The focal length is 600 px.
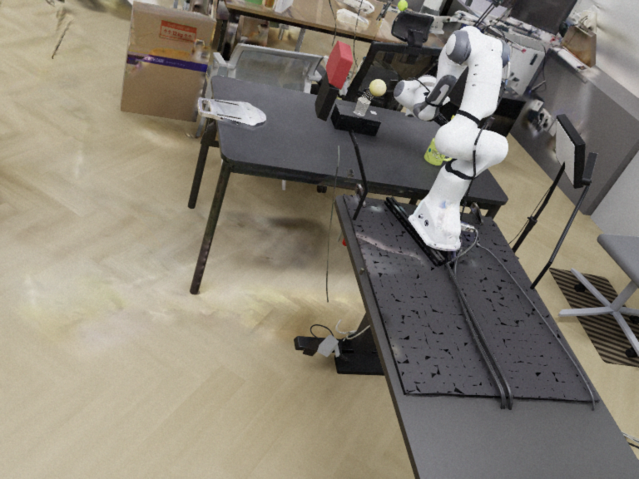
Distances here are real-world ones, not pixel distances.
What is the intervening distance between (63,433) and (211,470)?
0.508m

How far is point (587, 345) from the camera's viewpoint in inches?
129.36

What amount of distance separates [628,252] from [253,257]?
6.491ft

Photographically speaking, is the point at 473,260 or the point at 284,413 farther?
the point at 284,413

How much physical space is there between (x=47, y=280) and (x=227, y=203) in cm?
106.6

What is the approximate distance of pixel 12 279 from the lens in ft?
7.984

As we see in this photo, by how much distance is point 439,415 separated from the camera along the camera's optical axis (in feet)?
5.159

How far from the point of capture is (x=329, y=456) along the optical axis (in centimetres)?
225.8

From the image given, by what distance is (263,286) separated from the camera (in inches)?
112.38

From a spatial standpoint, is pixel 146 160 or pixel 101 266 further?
pixel 146 160

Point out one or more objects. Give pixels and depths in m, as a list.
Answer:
- silver metal plate (219, 111): 2.445 m
- black box (366, 128): 2.712 m

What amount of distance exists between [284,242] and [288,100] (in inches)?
30.10

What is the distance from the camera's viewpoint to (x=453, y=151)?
6.359ft

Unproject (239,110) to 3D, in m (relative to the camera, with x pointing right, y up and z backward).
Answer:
(-0.334, 0.538, -2.508)

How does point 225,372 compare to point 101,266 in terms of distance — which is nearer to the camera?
point 225,372

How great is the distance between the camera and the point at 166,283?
2.676 m

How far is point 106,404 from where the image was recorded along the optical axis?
214.1 cm

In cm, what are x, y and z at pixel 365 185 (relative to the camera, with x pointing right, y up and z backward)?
(15.5, 18.3, -202.3)
